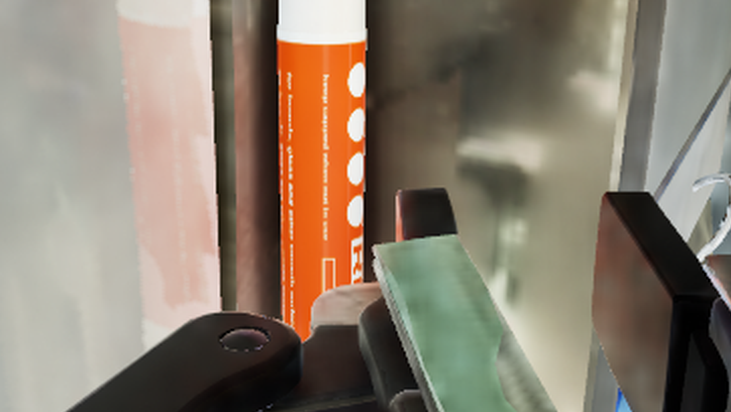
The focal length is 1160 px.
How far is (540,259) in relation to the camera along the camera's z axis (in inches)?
8.61

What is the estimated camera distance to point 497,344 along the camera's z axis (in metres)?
0.102

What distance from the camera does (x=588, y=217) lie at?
0.694 feet

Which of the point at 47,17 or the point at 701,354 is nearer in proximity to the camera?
the point at 701,354

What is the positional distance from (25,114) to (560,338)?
11.0cm

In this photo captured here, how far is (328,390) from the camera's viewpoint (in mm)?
119

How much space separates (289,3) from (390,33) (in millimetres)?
20

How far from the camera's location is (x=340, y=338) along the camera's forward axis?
0.129 m

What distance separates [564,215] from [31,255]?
9.6 cm

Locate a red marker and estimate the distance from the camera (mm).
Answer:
[318,118], 213 mm

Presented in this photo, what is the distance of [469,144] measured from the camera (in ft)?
0.712

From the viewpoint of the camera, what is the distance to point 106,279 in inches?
7.58

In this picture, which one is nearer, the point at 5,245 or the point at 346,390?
the point at 346,390

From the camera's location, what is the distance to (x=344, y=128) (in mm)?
214

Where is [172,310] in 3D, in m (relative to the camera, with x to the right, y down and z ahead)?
(-0.036, 0.019, 0.214)

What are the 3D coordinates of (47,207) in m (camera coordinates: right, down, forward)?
(-0.048, 0.000, 0.175)

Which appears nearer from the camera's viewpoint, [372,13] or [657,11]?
[657,11]
